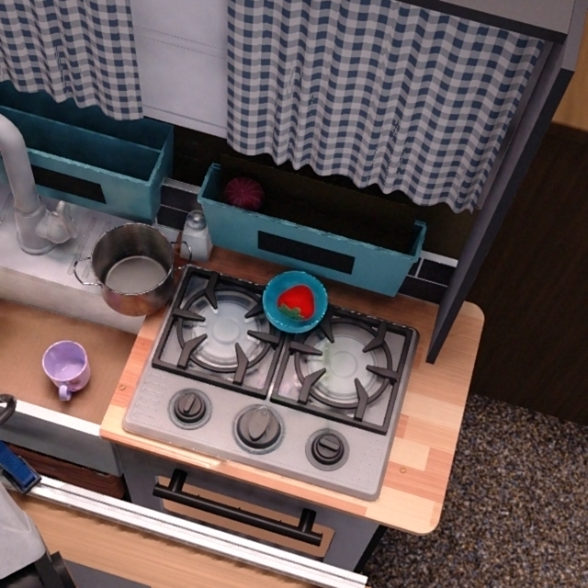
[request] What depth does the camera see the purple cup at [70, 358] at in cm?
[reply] Estimated at 121.7 centimeters.
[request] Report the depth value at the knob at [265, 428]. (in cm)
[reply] Looks like 107.5 centimeters.
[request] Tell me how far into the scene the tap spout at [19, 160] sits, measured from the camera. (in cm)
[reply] Depth: 104.4 centimeters.
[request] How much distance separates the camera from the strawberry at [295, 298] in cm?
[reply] I'd estimate 111.3 centimeters.
